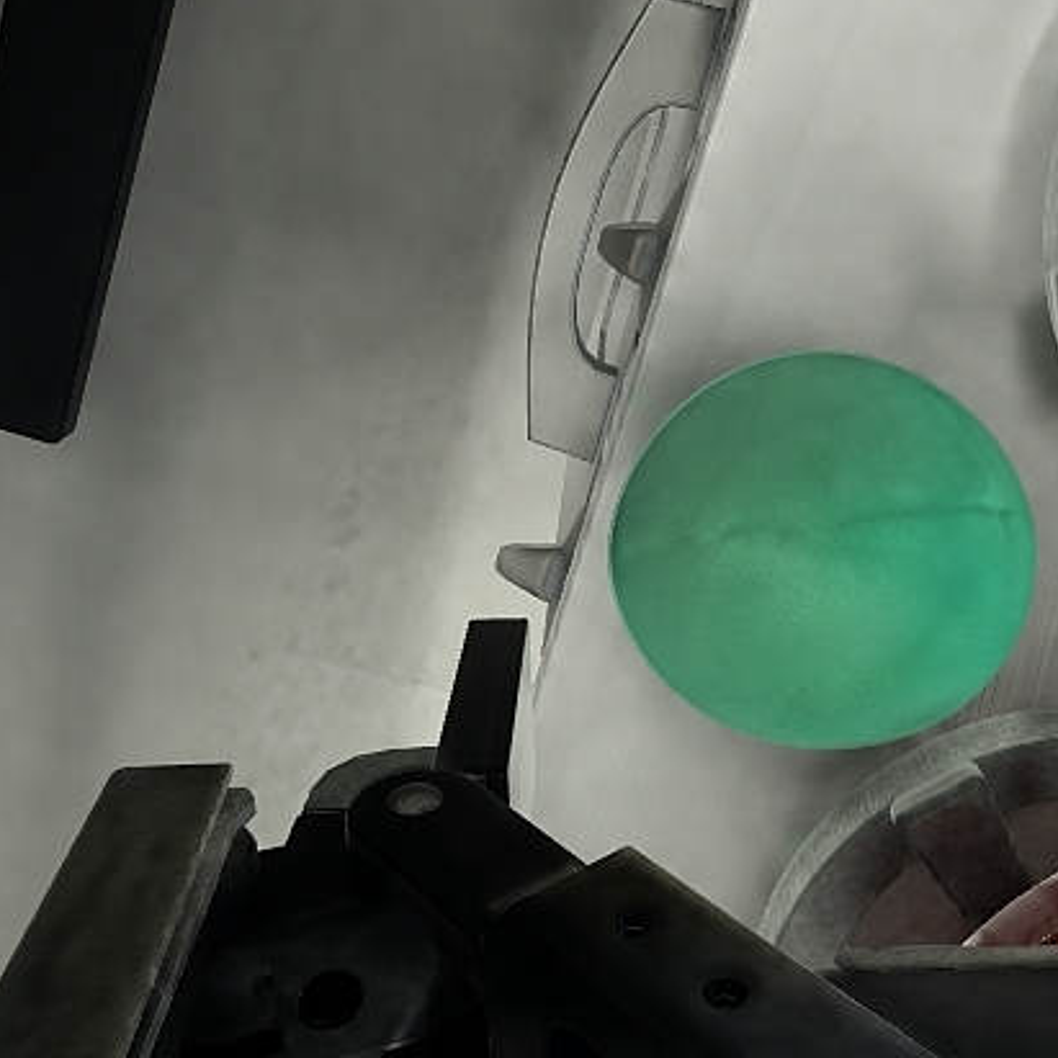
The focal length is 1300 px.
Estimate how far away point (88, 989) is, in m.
0.082
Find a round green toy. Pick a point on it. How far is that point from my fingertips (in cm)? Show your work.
Where the fingertips would meet: pixel (851, 644), depth ≈ 17.1 cm
Round green toy: pixel (822, 544), depth ≈ 18.3 cm
Ahead = object depth − fingertip depth = 18.3 − 17.1 = 1.2 cm
Right of the fingertips ≈ -0.2 cm
Down from the fingertips ≈ -1.2 cm
Distance = √(ahead² + right² + down²) = √(1.2² + (-0.2)² + (-1.2)²) = 1.7 cm
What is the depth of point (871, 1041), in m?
0.078
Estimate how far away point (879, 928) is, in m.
0.263
